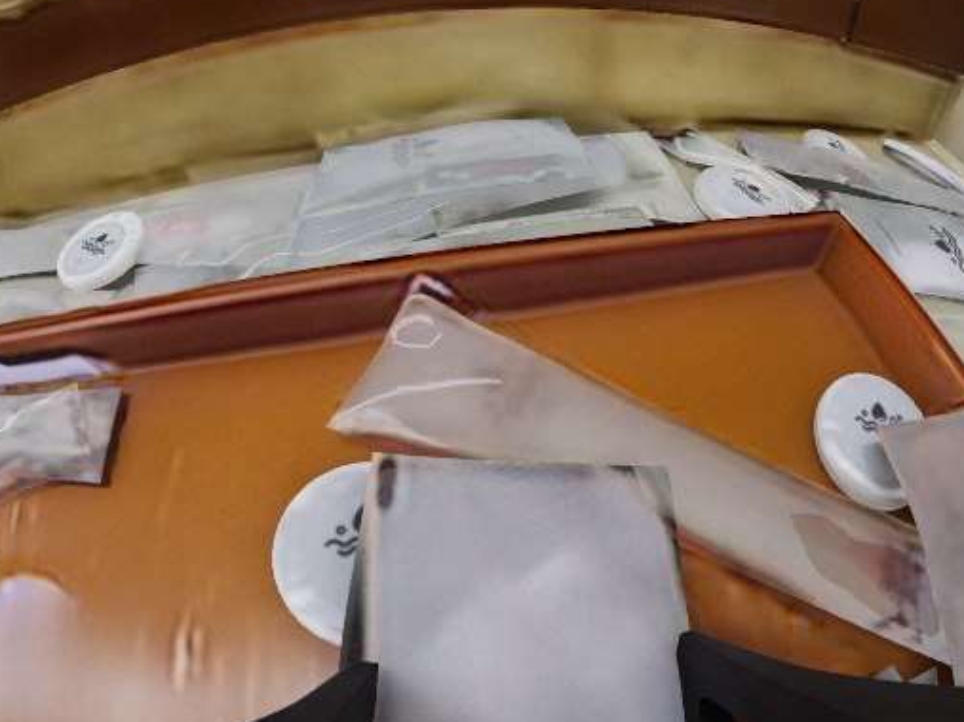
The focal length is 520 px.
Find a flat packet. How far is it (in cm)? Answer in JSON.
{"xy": [476, 141], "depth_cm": 19.6}
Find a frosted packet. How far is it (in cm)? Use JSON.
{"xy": [552, 690], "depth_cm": 7.2}
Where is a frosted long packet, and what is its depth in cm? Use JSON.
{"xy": [829, 546], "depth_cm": 9.4}
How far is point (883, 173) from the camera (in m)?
0.207
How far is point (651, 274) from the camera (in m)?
0.153
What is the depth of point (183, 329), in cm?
13.3
